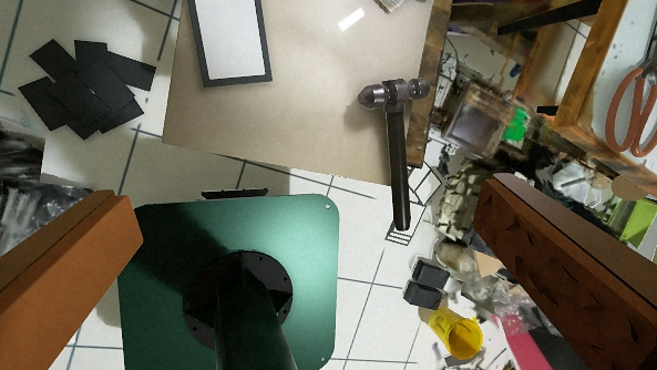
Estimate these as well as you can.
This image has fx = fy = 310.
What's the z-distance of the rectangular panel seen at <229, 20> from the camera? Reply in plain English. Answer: 27.7 cm from the camera.
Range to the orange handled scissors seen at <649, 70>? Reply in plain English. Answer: Around 35.0 cm.
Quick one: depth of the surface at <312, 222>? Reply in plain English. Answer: 76.6 cm from the camera.
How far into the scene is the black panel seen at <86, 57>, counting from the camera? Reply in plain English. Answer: 70.0 cm, roughly.
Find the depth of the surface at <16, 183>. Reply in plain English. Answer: 65.5 cm or so.
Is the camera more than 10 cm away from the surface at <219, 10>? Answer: Yes.
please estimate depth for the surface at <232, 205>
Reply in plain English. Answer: It's about 67.9 cm away.
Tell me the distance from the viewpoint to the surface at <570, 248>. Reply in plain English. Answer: I'd say 4.6 cm.
